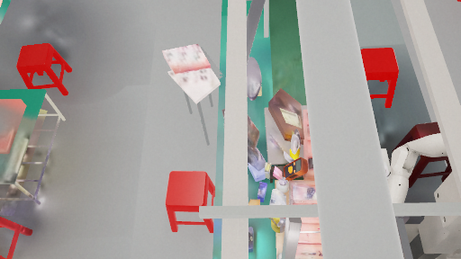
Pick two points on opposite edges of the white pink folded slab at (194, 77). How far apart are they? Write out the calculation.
True size ~ 23.0 cm
Edge pixels: (182, 89), (204, 69)
Size in pixels = sqrt((204 - 182)**2 + (89 - 69)**2) = 30 px
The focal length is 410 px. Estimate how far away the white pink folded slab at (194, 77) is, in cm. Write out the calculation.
Depth = focal length * true size / size in pixels = 410 * 23.0 / 30 = 314.3 cm
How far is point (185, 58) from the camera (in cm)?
308.9
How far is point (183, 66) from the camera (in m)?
3.049
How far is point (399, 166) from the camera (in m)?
2.133
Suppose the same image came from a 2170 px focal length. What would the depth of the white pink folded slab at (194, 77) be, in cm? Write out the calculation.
Depth = focal length * true size / size in pixels = 2170 * 23.0 / 30 = 1663.7 cm
